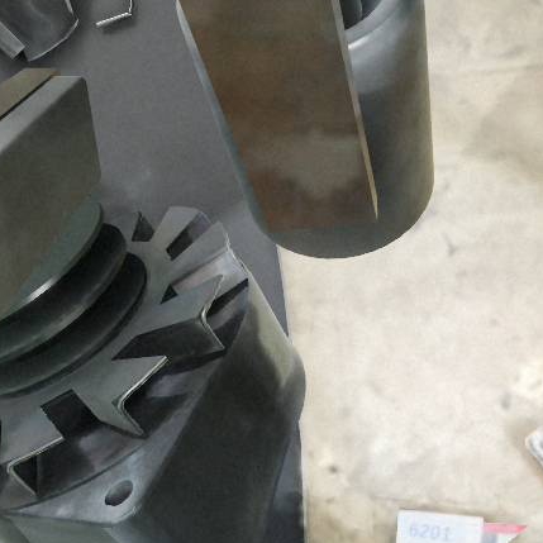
Input: Which has the larger distance to the camera, pixel (x=46, y=203) or the metal cooling fan at (x=203, y=266)?
Output: the metal cooling fan at (x=203, y=266)
Input: Need the farther of pixel (x=105, y=74) and pixel (x=70, y=495) from the camera.
Output: pixel (x=105, y=74)
Input: Between pixel (x=224, y=80) and the metal cooling fan at (x=203, y=266), what's the distance?
Output: 23.6 cm
Input: Distance of pixel (x=286, y=495) relative to pixel (x=147, y=432)?
Output: 13.3 cm
Input: quick q: pixel (x=286, y=495) farther from cam than pixel (x=70, y=143)? (yes/no)
Output: yes
Input: i need the depth for pixel (x=224, y=80)
Output: 8.1 cm
